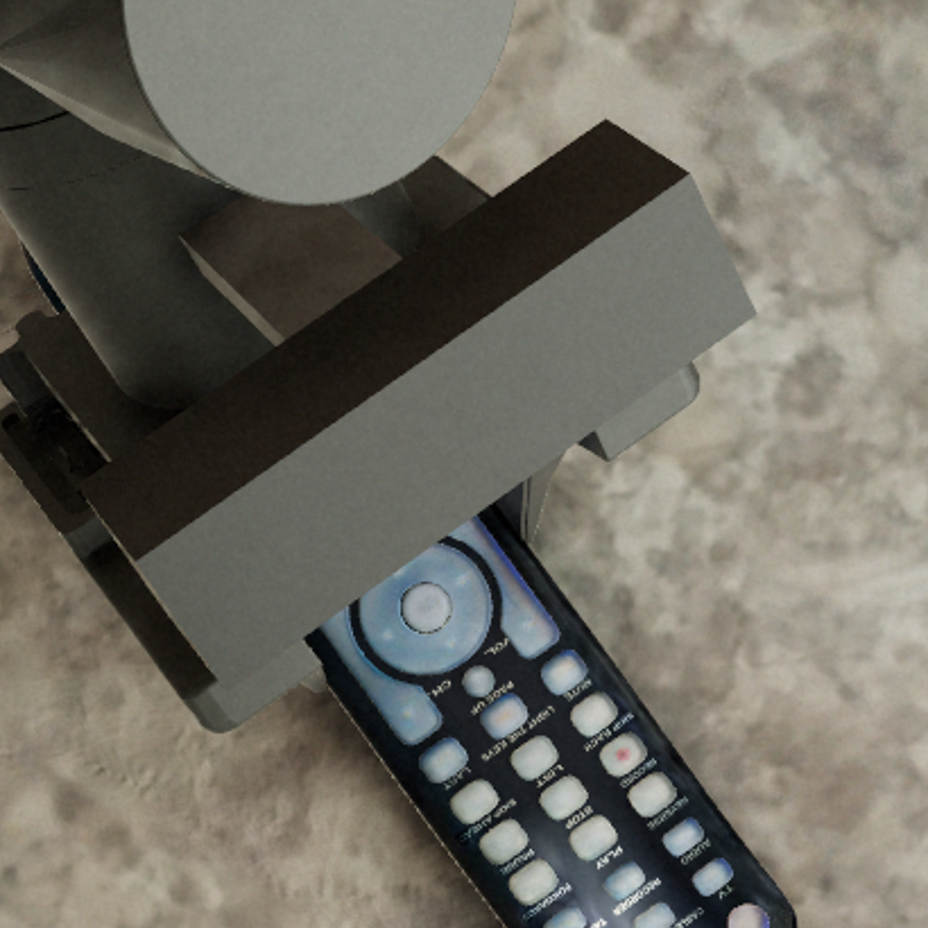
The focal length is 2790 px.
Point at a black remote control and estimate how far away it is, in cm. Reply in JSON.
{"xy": [630, 879], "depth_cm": 54.0}
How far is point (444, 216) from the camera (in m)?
0.456
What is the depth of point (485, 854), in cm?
54.1
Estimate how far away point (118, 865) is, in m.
0.557
